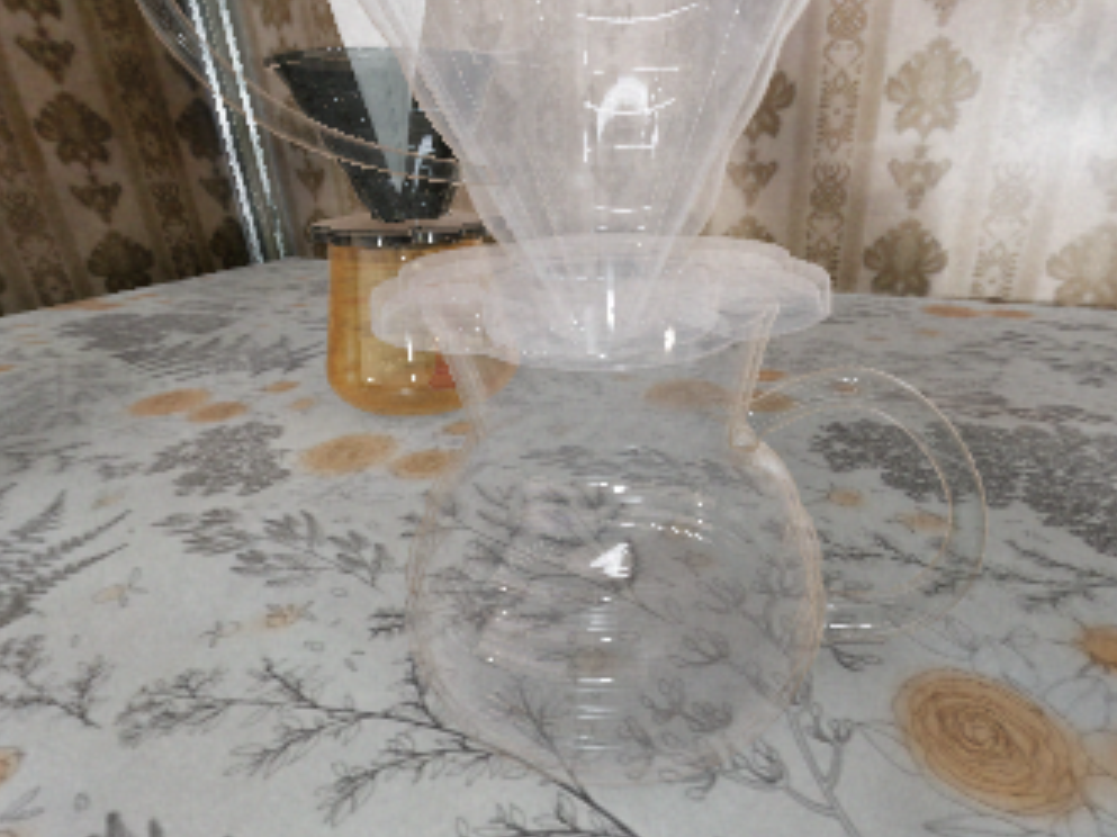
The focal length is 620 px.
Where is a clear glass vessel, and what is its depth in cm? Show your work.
Location: (602, 541)
Edges: (405, 577), (984, 546)
Apparent span = sqrt((984 - 405)^2 + (577 - 546)^2) = 580 px
Actual span: about 12.4 cm
Distance from the camera = focal length * actual span / apparent span = 620 * 12.4 / 580 = 13.3 cm
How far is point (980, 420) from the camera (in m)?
0.301
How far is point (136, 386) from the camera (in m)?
0.379
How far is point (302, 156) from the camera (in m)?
0.789
